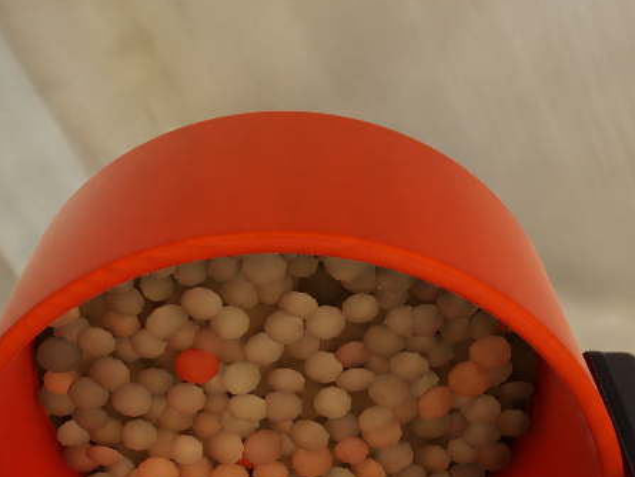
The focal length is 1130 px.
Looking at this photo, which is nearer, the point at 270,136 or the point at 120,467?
the point at 270,136

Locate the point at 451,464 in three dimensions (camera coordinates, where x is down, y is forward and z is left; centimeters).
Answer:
(3.1, 15.5, -1.8)

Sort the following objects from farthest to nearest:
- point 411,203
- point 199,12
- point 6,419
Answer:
point 199,12 > point 6,419 > point 411,203

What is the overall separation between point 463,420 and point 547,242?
0.099 metres

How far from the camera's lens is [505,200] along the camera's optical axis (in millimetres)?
236

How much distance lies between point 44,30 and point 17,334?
121 millimetres

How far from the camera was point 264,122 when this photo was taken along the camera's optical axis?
130 millimetres

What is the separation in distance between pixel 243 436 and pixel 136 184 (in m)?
0.043

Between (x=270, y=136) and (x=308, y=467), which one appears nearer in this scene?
(x=270, y=136)

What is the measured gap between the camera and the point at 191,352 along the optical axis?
143 millimetres

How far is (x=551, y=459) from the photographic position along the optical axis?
0.142m

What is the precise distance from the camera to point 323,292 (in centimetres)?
14.2

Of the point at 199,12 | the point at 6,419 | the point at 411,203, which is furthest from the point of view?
the point at 199,12

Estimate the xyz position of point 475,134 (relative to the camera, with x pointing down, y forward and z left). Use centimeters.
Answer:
(-2.1, 22.9, -3.2)

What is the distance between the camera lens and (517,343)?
146 millimetres

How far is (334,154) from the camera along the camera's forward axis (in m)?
0.123

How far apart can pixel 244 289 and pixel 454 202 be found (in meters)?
0.030

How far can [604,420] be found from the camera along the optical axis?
0.377 ft

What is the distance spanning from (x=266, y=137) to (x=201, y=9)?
3.82 inches

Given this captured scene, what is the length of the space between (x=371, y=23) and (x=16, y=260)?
3.59 inches

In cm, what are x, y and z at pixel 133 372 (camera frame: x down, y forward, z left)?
(1.7, 14.7, 2.4)

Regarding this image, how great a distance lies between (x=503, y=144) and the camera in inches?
9.06

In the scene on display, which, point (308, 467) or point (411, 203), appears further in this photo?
point (308, 467)
